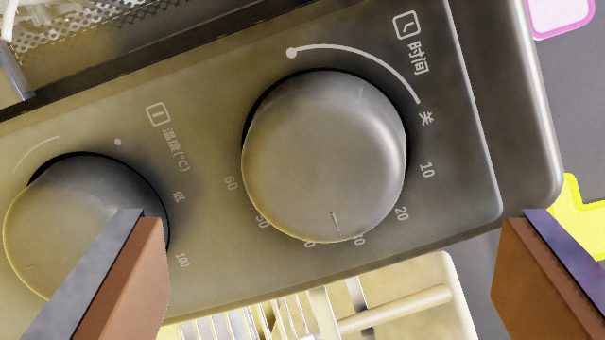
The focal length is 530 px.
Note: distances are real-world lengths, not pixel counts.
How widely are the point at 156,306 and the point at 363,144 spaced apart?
5.0cm

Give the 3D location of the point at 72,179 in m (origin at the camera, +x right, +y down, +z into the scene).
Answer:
(-0.052, 0.002, 0.121)

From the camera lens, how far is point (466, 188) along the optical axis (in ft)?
0.410

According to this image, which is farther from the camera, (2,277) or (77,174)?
(2,277)

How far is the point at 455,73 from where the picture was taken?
0.380 feet

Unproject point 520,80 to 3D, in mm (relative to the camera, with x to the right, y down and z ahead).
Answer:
(47, -19, 115)

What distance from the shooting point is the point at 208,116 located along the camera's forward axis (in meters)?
0.126

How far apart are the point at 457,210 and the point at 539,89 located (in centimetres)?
3.3

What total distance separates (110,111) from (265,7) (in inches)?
1.76

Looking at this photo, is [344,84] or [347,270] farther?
[347,270]

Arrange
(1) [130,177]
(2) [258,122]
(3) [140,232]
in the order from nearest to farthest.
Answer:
(3) [140,232], (2) [258,122], (1) [130,177]

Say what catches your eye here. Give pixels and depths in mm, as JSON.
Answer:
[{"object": "wooden handled utensil", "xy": [388, 312], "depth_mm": 340}]

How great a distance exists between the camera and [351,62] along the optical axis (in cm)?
11.7

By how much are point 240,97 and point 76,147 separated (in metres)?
0.044

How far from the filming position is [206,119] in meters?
0.126

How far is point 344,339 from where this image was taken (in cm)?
37.9

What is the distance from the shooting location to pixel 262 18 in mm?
124

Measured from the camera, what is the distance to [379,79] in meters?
0.118
